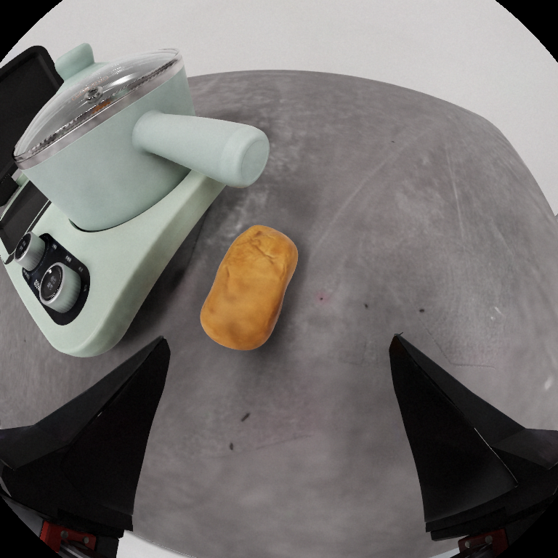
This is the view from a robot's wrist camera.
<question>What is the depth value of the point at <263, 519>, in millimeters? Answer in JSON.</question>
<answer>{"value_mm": 118}</answer>
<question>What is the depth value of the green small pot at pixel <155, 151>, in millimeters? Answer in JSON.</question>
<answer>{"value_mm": 116}</answer>
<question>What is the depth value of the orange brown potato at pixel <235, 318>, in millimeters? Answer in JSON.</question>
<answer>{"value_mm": 132}</answer>
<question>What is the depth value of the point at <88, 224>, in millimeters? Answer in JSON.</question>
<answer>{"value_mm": 150}</answer>
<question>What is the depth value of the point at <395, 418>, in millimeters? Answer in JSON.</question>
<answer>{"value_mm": 149}</answer>
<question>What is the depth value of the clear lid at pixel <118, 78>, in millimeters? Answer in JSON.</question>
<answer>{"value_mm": 87}</answer>
